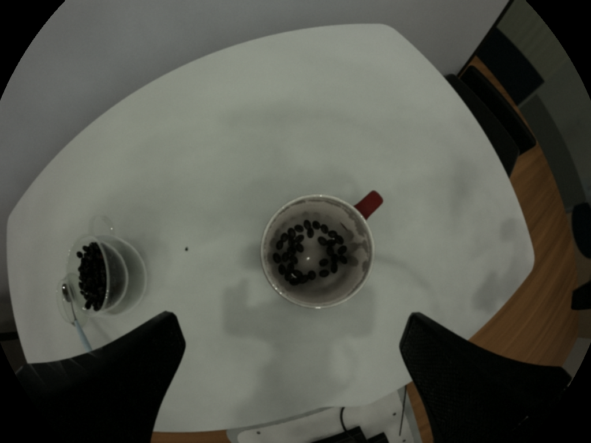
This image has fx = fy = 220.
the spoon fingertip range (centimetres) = 40.7
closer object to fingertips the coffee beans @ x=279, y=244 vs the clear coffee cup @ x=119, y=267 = coffee beans
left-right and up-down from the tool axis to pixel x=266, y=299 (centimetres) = left 2.9, down 6.7
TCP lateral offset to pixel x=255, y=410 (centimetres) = left 4.7
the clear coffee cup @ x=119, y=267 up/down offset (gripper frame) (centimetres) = down 1.9
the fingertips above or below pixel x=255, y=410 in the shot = above
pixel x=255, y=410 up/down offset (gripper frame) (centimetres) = down 20.1
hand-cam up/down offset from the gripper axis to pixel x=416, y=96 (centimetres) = up 19.7
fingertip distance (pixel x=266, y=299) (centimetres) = 14.7
